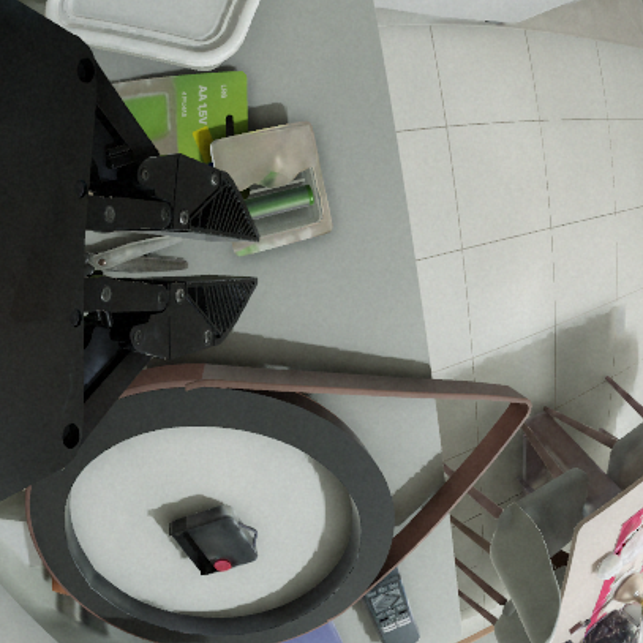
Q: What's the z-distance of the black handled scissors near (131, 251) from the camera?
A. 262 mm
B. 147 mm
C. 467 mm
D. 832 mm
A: A. 262 mm
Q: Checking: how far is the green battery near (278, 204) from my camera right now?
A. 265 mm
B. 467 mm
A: A. 265 mm
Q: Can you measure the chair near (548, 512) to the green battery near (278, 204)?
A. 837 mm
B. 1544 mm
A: B. 1544 mm
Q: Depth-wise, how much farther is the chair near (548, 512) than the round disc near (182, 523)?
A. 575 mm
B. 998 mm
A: B. 998 mm
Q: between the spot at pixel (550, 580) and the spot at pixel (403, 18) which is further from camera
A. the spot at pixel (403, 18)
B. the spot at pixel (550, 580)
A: A. the spot at pixel (403, 18)
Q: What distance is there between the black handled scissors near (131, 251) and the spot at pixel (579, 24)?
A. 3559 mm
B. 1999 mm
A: B. 1999 mm
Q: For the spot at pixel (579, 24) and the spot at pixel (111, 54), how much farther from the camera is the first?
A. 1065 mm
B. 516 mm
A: A. 1065 mm
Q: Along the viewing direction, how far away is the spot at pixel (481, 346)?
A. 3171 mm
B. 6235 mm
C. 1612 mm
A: C. 1612 mm
